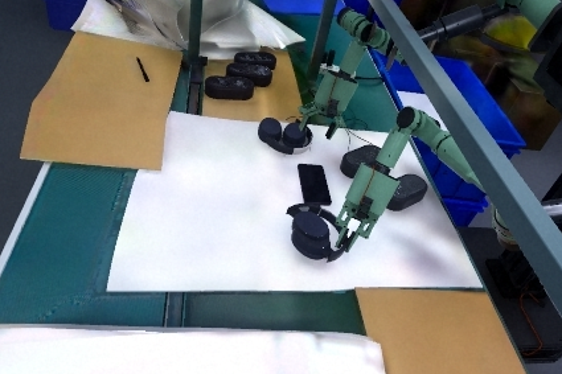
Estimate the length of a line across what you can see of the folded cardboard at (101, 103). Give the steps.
Real span ≈ 35.6 cm
Edge pixels: (39, 92), (167, 116)
Span in the image = √((167 - 39)² + (116 - 92)²) = 130 px
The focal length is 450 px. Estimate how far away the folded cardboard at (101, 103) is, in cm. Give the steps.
Distance from the camera = focal length · real span / span in the image = 450 · 35.6 / 130 = 123.2 cm
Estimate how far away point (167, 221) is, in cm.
108.1
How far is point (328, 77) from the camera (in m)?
1.234
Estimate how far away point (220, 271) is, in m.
1.009
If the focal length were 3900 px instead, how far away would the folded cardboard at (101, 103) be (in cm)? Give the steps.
Distance from the camera = focal length · real span / span in the image = 3900 · 35.6 / 130 = 1068.0 cm
